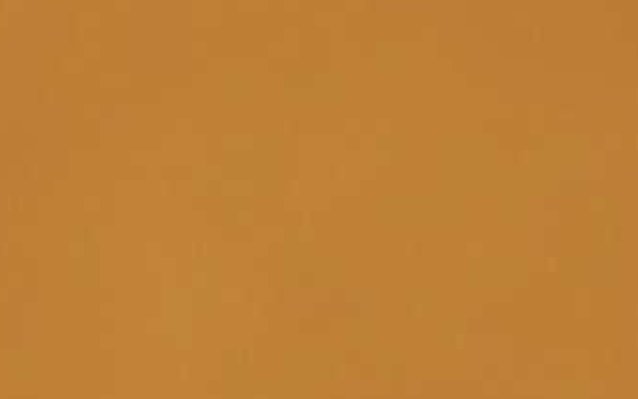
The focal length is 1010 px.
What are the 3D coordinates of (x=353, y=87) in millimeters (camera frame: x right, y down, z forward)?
(3, -10, 95)

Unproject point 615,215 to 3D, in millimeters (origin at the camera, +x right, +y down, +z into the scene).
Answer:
(30, 2, 102)

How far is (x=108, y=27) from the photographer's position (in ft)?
0.30

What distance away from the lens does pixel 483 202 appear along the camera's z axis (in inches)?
3.95

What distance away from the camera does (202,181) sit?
0.317 ft

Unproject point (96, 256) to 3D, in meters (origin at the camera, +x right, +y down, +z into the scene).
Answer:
(-0.022, 0.006, 0.098)

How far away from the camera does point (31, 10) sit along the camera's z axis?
9.0 centimetres

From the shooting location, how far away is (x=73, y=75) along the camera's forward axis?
0.303 ft

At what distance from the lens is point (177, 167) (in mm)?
96

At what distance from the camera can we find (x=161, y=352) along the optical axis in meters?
0.10

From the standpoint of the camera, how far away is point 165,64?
0.09 metres

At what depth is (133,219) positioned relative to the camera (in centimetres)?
9.7
